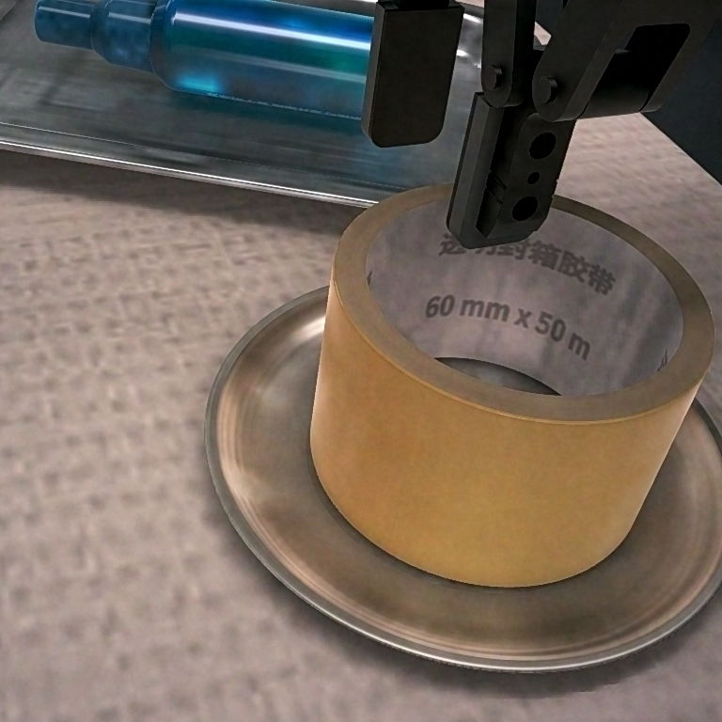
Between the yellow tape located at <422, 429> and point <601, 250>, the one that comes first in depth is the yellow tape located at <422, 429>.
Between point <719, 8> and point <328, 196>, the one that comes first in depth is point <719, 8>.
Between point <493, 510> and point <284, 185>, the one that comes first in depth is point <493, 510>.
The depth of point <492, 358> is 30.0 cm.
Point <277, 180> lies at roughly 33.4 cm from the camera.
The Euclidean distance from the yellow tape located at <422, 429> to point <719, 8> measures 9.9 cm.
